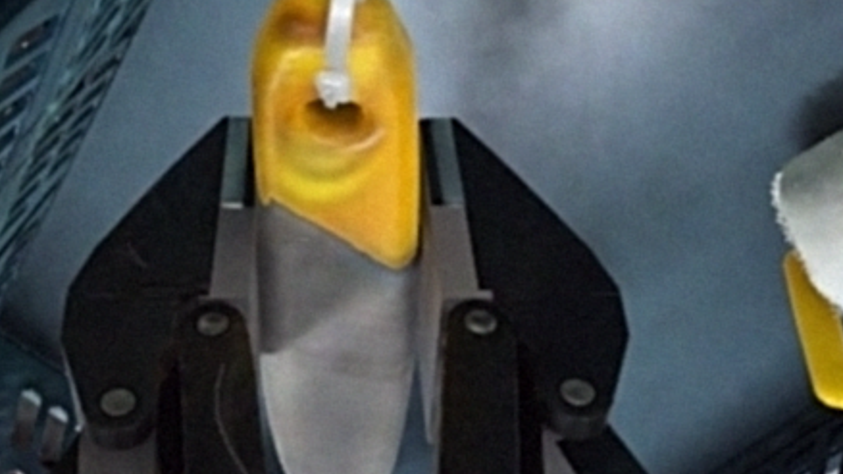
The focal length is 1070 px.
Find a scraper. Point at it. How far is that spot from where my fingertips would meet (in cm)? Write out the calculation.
Where the fingertips would meet: at (337, 197), depth ≈ 16.4 cm
Scraper: at (353, 66), depth ≈ 11.6 cm
Forward = object depth - fingertip depth = 11.6 - 16.4 = -4.8 cm
Right of the fingertips ≈ 0.0 cm
Down from the fingertips ≈ -1.8 cm
Total distance = sqrt(forward^2 + right^2 + down^2) = sqrt((-4.8)^2 + 0.0^2 + (-1.8)^2) = 5.1 cm
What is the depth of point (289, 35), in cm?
11.5
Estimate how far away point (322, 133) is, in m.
0.12
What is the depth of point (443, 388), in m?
0.12
